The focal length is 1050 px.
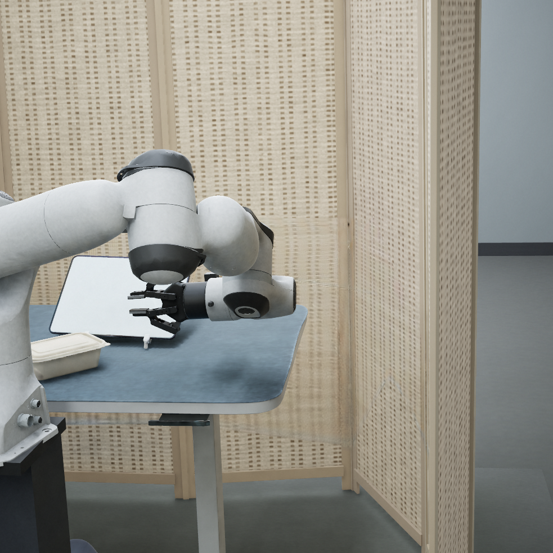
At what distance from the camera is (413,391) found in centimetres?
276.4

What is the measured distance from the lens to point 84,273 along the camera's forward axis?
2.50 m

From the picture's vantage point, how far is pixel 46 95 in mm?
3014

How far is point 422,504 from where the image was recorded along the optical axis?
9.122ft

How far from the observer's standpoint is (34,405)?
1.80m

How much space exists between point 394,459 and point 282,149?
93.3 cm

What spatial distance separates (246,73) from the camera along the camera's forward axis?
296.3 centimetres

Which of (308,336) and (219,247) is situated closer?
(219,247)

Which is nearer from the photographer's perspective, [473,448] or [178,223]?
[178,223]

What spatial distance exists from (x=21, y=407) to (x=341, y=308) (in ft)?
4.91

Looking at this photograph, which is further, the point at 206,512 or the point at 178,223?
the point at 206,512

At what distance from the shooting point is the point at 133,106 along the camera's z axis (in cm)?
298.4

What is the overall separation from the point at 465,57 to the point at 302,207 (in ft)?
4.23

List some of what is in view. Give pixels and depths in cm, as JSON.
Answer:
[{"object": "beige container", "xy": [85, 360], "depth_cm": 220.7}]

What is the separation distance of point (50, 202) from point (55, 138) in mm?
1467

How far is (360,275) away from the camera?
9.953 feet

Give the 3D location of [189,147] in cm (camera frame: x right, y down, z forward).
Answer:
(-24.8, -37.0, 300.1)

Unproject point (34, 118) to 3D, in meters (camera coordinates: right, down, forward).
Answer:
(-0.700, -0.456, 3.034)
